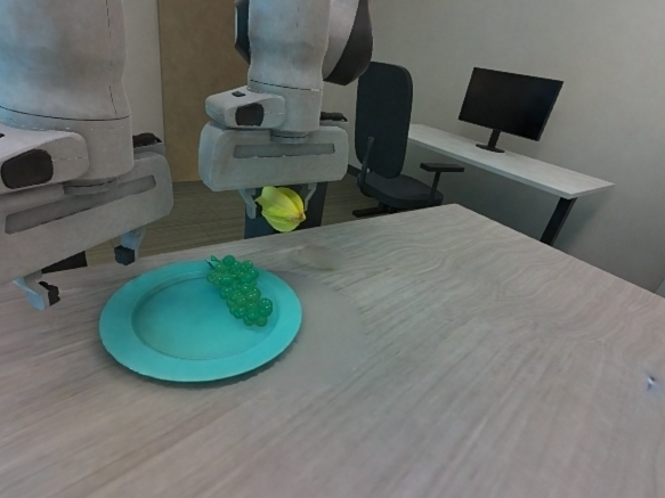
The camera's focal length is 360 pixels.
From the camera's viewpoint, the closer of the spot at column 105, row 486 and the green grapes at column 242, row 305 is the spot at column 105, row 486.
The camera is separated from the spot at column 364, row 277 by twenty-five inches.
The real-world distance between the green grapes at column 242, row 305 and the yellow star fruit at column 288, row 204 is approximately six inches.
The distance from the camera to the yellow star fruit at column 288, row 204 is eighteen inches.
